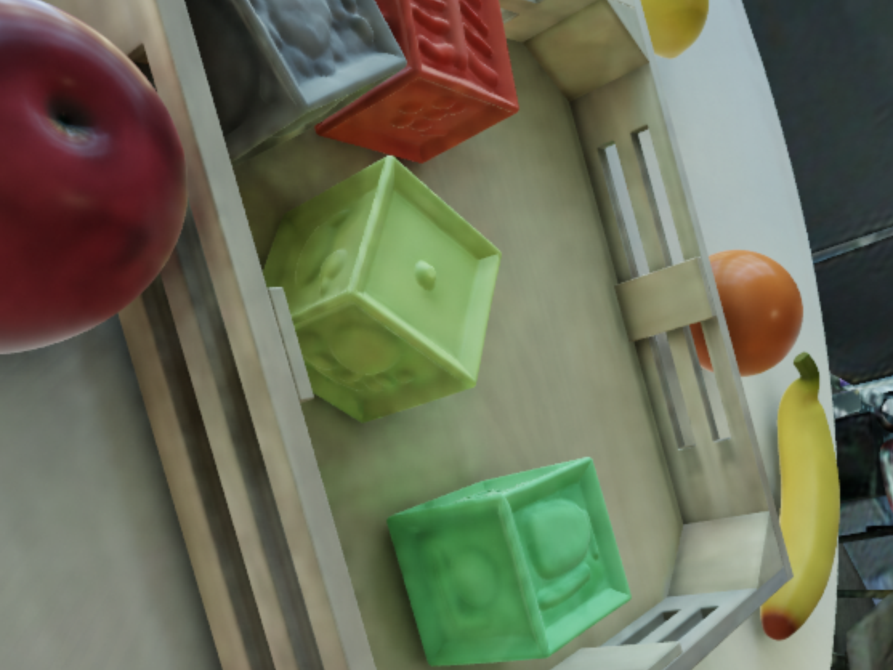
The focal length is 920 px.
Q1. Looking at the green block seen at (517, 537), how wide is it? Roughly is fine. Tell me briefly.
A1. Close to 0.07 meters.

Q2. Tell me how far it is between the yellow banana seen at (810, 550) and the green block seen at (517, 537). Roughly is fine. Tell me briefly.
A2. Best guess: 0.31 meters.

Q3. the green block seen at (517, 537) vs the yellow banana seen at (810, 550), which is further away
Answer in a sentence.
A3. The yellow banana is the more distant one.

